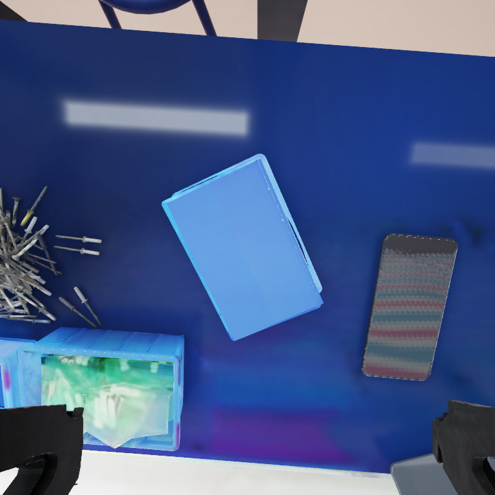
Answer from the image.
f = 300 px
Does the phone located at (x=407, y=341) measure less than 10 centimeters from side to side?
yes
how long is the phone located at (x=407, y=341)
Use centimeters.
around 14.9 centimeters
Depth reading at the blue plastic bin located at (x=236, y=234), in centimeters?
around 24.5 centimeters
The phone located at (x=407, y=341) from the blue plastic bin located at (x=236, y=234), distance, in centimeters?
around 20.6 centimeters
